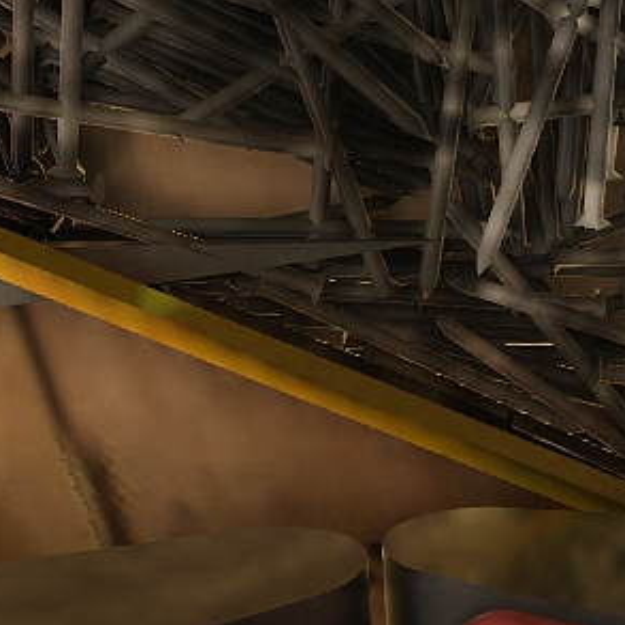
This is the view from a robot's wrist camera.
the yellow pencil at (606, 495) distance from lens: 0.107 metres.
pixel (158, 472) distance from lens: 0.124 metres.
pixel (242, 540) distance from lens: 0.105 metres.
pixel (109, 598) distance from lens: 0.090 metres.
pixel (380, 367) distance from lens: 0.110 metres.
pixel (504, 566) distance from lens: 0.090 metres.
